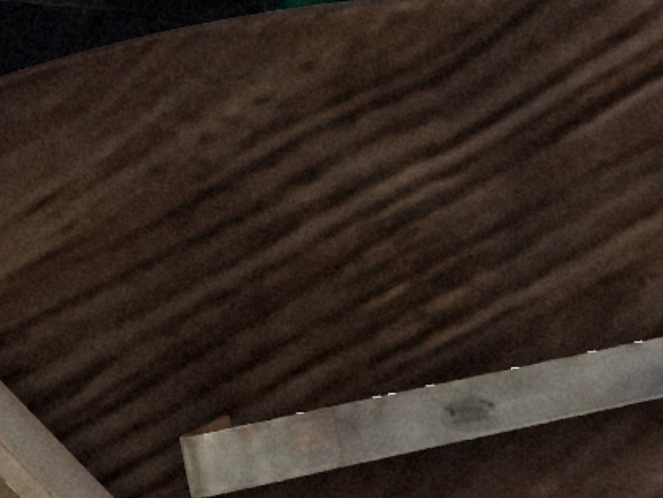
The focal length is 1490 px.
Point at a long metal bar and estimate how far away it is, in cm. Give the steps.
Pixel: (662, 371)
Opposite edges: (498, 370), (511, 429)
Apparent span = √((511 - 498)² + (429 - 370)²) = 60 px
Actual span ≈ 1.2 cm
Depth = focal length × actual span / apparent span = 1490 × 1.2 / 60 = 29.8 cm
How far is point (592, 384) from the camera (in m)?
0.303
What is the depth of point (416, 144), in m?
0.335
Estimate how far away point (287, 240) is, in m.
0.335
